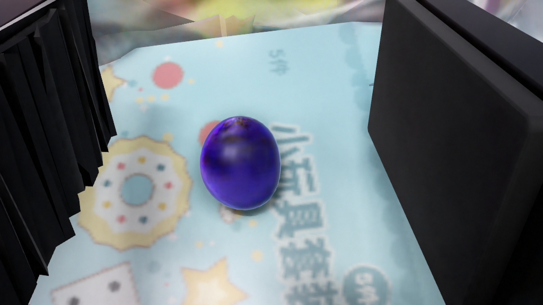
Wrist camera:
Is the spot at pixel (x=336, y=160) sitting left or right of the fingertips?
Right.

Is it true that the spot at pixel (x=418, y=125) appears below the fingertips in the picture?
Yes.

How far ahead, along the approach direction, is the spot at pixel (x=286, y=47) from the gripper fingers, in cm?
3.9cm.

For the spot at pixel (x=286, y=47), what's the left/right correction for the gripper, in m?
Right by 0.011m.

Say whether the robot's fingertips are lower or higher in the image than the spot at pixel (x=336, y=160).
Higher.

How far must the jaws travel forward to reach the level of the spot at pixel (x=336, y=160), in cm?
1.2cm.

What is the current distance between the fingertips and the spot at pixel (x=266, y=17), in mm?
53mm.

